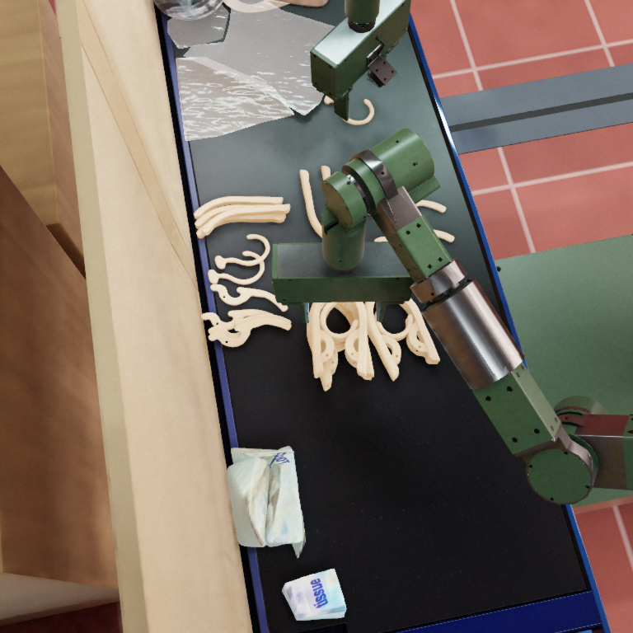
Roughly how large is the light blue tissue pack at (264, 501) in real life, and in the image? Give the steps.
Real size: about 12.0 cm
Endpoints: (258, 449), (271, 546)
Size in pixels = sqrt((271 - 258)^2 + (546 - 449)^2) = 98 px
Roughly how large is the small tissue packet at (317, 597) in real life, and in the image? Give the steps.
Real size: about 6.4 cm
Endpoints: (290, 606), (341, 591)
Size in pixels = sqrt((341 - 290)^2 + (606 - 591)^2) = 53 px
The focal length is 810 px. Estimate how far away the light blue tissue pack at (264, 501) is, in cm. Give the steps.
Depth = focal length * real size / size in pixels = 810 * 12.0 / 98 = 99.2 cm
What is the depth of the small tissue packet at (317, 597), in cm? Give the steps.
Depth = focal length * real size / size in pixels = 810 * 6.4 / 53 = 97.8 cm
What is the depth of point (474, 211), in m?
1.166
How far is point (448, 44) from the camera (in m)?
2.166
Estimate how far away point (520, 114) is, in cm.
208.2
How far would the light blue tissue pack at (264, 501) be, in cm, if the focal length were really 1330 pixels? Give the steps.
Depth = focal length * real size / size in pixels = 1330 * 12.0 / 98 = 162.9 cm
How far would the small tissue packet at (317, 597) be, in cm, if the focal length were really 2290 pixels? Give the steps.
Depth = focal length * real size / size in pixels = 2290 * 6.4 / 53 = 276.5 cm
